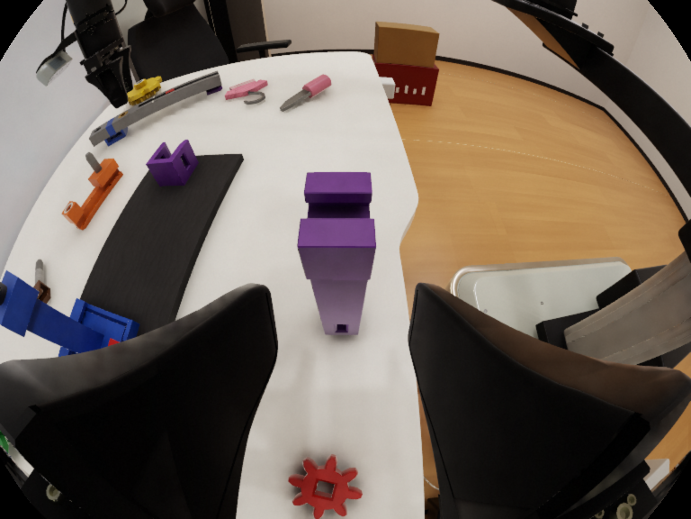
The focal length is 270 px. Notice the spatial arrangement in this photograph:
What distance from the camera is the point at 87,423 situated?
0.01 m

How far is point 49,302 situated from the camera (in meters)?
0.16

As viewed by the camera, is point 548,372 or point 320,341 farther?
point 320,341

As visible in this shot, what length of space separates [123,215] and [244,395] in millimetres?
252

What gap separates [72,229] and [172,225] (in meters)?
0.18

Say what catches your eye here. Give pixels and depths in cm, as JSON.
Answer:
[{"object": "beam", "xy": [133, 115], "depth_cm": 28.1}, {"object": "sliding bracket", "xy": [110, 173], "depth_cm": 22.3}, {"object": "purple post", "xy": [336, 209], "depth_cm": 8.7}, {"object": "pinion", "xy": [314, 497], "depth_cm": 10.4}, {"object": "carton", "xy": [399, 37], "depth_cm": 123.3}]

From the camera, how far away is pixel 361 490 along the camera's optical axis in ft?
0.37

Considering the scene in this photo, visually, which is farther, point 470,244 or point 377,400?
point 470,244

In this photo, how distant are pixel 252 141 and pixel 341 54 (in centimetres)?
30.2

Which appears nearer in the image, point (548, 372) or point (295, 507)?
point (548, 372)

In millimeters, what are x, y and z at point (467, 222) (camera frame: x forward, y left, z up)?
(1133, -543, 166)

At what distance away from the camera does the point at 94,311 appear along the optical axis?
14.6 centimetres

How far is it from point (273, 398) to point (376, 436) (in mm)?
63

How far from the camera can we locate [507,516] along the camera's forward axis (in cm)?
2.0

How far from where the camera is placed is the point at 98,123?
13.66 inches

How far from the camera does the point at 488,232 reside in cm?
110.6

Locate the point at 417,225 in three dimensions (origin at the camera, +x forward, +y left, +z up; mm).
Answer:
(1119, -300, 142)

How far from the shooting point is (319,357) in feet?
0.51
